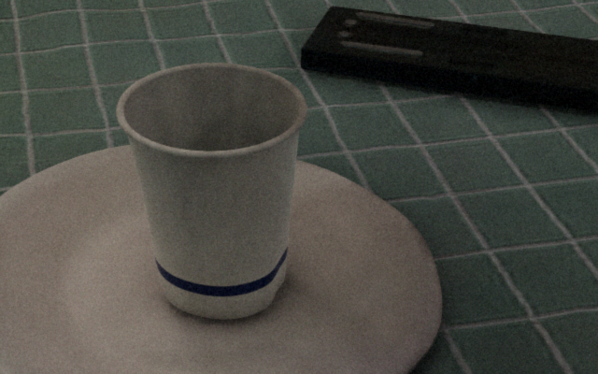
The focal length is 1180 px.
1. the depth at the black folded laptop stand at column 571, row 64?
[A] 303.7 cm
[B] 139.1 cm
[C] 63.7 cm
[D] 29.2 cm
[C]
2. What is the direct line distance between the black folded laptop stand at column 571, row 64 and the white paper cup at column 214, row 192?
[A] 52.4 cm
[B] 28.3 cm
[B]
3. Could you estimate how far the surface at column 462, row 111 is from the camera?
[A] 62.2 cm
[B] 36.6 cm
[A]
